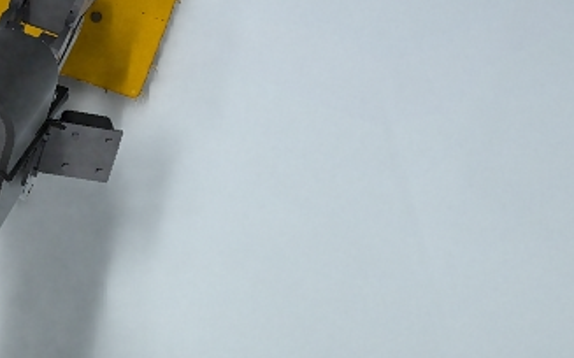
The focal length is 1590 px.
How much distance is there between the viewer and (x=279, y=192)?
2.828ft

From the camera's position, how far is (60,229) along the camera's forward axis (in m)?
0.854

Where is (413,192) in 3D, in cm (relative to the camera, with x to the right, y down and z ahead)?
(6.9, 0.7, 86.6)

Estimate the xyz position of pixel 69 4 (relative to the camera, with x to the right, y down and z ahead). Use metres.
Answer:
(-0.103, -0.083, 0.753)

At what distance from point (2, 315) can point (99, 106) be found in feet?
0.400

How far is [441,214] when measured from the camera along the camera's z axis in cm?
86.6

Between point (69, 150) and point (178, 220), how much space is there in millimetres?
143

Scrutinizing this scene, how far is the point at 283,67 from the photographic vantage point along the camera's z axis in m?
0.867

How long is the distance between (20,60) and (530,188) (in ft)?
1.036

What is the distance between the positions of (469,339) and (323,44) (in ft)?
0.589

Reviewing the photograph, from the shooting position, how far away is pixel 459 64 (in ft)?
2.864

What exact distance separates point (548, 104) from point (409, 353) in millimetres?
158

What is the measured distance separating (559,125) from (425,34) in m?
0.090

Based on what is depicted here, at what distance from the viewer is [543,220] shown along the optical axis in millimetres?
869

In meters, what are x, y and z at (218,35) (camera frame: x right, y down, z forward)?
(-0.037, -0.078, 0.867)

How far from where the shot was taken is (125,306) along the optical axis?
0.853 metres

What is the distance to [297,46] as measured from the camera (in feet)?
2.850

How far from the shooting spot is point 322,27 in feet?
2.855
